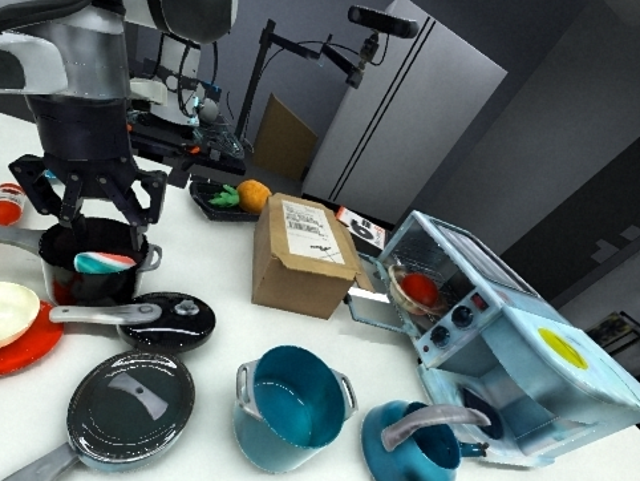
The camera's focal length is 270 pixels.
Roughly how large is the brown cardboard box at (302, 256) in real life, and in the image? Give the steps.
True size ≈ 23.6 cm
Edges: (253, 245), (364, 270)
Size in the image = sqrt((364 - 253)^2 + (270 - 245)^2) = 114 px
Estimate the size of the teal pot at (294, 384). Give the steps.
True size ≈ 13.6 cm
Edges: (236, 439), (334, 369)
Size in the image = sqrt((334 - 236)^2 + (439 - 369)^2) = 120 px
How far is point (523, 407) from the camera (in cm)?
43.7
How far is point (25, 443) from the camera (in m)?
0.25
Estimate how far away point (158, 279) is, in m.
0.45
